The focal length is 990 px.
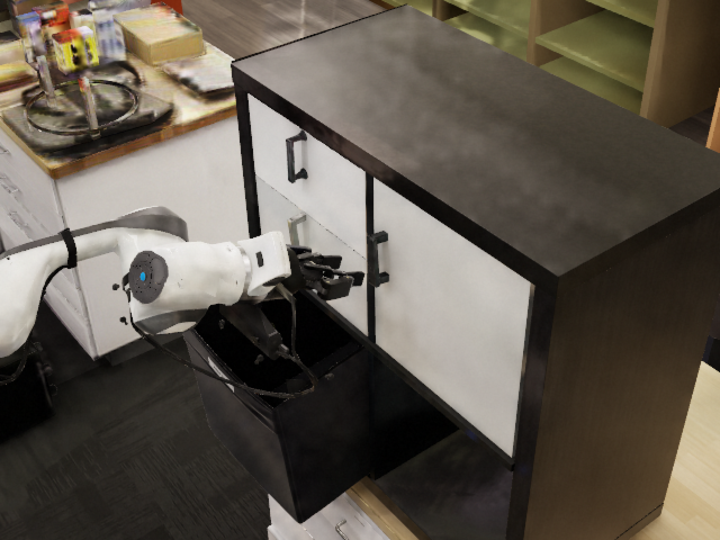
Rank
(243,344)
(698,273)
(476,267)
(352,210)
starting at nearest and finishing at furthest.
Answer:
(476,267) → (698,273) → (352,210) → (243,344)

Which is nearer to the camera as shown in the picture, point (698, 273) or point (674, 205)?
point (674, 205)

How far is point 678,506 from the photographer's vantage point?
6.184 ft

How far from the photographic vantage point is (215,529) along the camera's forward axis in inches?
114.63

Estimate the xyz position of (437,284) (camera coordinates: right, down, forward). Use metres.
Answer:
(0.113, 0.021, 1.445)

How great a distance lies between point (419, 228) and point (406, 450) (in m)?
0.632

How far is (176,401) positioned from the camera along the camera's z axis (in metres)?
3.336

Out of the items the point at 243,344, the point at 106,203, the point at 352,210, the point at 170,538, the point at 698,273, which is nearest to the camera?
the point at 698,273

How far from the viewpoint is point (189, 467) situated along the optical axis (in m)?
3.102

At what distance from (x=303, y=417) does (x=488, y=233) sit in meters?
0.559

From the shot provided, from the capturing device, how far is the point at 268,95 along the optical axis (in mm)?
1627

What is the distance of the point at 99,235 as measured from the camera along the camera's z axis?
133.9 centimetres

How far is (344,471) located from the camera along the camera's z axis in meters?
1.840

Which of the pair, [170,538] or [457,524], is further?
[170,538]

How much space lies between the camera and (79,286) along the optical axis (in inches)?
126.04

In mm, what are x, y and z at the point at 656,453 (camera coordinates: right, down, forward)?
(509, 316, 1696)

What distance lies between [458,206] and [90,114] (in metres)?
1.921

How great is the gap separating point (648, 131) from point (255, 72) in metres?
0.647

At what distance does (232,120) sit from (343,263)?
170.3 cm

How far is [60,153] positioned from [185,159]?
408 mm

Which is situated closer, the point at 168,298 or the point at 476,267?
the point at 168,298

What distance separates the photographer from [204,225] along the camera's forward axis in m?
3.380

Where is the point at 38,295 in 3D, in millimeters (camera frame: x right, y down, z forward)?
(-420, 33, 1291)
